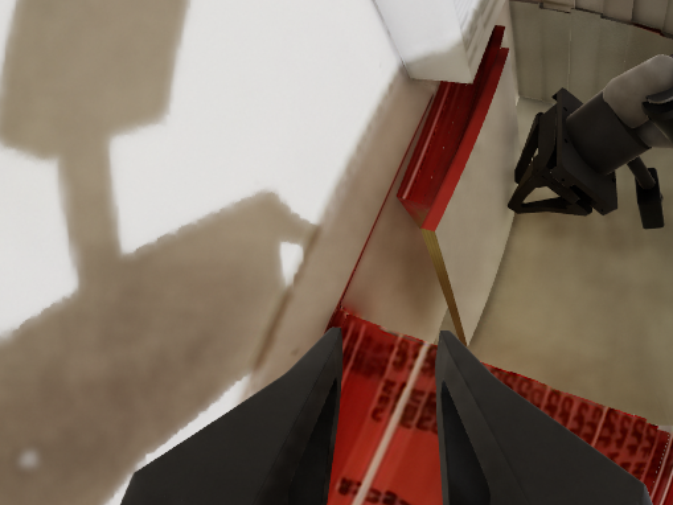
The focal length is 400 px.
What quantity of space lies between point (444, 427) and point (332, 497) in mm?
112

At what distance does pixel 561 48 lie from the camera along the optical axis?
1.183ft

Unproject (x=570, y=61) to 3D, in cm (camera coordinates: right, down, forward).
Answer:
(26.4, -23.1, 36.9)

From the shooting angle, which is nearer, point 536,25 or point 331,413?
point 331,413

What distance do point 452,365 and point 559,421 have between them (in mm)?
104

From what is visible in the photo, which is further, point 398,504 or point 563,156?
point 563,156

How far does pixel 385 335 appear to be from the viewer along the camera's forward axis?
0.629ft

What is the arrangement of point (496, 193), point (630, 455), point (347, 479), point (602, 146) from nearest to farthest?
point (630, 455), point (347, 479), point (602, 146), point (496, 193)

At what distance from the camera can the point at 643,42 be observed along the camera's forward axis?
0.284 metres

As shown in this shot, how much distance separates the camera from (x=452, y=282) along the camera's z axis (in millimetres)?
242

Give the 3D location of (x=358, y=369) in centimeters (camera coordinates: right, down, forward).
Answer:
(1.1, 5.8, 19.0)

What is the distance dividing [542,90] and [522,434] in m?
0.514

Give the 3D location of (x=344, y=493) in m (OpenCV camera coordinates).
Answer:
(0.002, 0.117, 0.168)

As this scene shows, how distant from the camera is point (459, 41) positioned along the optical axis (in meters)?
0.176

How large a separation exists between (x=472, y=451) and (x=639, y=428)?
0.367ft

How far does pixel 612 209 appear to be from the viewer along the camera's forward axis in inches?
9.75

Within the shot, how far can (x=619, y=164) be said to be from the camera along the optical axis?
23.9 centimetres

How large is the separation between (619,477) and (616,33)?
446 millimetres

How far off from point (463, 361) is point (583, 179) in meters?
0.233

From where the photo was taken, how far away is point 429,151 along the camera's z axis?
23.5 centimetres

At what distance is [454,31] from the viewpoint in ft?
0.558

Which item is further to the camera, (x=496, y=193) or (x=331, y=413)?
(x=496, y=193)

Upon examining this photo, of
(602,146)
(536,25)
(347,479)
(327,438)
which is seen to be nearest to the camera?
(327,438)
